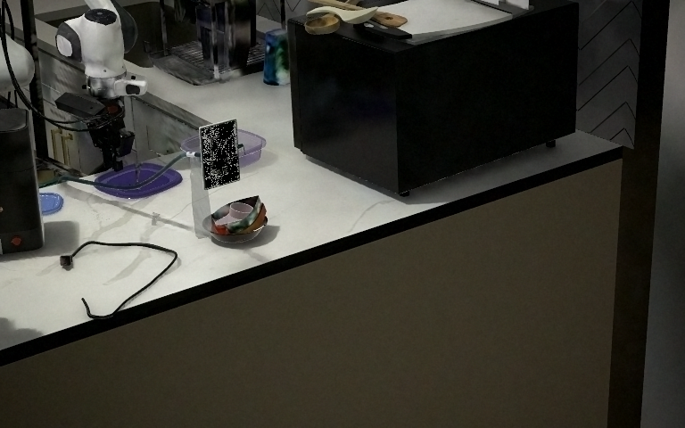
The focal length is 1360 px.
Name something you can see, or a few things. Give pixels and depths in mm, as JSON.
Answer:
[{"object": "wooden spatula", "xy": [395, 23], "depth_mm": 2817}, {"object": "black microwave", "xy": [406, 111], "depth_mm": 2774}, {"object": "dish rack", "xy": [180, 62], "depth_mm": 3784}]

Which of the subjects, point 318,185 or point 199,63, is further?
point 199,63

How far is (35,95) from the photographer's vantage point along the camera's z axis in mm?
3553

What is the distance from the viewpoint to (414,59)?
2746 mm

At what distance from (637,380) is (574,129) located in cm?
65.4

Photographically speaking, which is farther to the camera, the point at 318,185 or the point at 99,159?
the point at 99,159

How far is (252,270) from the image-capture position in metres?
2.585

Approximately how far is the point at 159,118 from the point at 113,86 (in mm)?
679

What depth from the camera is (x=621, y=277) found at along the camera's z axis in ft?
10.694

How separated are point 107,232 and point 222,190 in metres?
0.300

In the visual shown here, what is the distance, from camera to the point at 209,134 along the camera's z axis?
7.996 feet

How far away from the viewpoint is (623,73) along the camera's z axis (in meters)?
3.065

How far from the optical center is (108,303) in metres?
2.459

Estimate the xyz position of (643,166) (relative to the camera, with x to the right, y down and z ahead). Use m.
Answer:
(0.687, -0.109, 3.106)

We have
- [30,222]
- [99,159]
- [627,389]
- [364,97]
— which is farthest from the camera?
[99,159]

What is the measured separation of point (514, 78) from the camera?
2.942 meters

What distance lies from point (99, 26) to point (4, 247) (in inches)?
20.67

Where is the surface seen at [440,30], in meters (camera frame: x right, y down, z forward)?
(0.199, -0.373, 2.771)
